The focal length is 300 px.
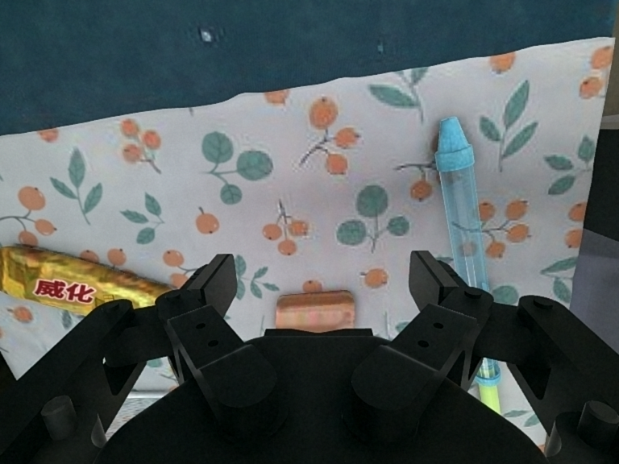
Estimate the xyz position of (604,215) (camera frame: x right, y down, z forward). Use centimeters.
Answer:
(40.4, -2.3, 41.5)

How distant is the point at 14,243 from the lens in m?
0.347

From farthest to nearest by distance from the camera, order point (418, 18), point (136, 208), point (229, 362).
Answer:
point (136, 208), point (418, 18), point (229, 362)

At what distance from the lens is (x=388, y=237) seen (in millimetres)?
327

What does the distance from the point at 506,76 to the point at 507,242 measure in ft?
0.537

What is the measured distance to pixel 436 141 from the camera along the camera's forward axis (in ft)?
0.961

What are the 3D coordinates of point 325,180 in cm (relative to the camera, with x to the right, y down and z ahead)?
(1.6, -5.2, 30.9)

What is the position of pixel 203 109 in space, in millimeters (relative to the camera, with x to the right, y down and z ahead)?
(-102, -118, 291)

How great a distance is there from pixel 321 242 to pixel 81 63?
0.943ft

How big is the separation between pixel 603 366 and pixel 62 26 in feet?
1.363

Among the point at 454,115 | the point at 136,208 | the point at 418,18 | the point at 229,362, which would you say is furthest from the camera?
the point at 136,208

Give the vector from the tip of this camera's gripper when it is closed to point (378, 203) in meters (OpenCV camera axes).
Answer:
(0.066, -0.047, 0.162)

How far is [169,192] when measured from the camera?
32.0cm

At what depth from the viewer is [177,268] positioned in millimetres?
349

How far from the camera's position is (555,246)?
32.3 cm

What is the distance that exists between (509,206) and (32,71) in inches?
19.13

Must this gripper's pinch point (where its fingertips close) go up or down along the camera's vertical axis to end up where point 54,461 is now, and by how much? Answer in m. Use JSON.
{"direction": "down", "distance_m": 0.029}

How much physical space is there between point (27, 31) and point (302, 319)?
38.8cm

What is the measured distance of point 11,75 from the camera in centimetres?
28.8

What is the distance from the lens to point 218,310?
0.413 ft

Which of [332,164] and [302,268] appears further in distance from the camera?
[302,268]

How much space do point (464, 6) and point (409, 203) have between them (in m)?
0.175

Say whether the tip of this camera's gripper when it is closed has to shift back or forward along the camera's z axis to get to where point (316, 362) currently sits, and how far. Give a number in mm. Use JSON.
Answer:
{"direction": "back", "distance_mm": 79}

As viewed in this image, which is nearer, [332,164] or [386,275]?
[332,164]

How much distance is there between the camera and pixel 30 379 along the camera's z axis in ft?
0.233

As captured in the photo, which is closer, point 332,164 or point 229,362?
point 229,362

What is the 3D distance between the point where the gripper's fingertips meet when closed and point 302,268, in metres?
0.192
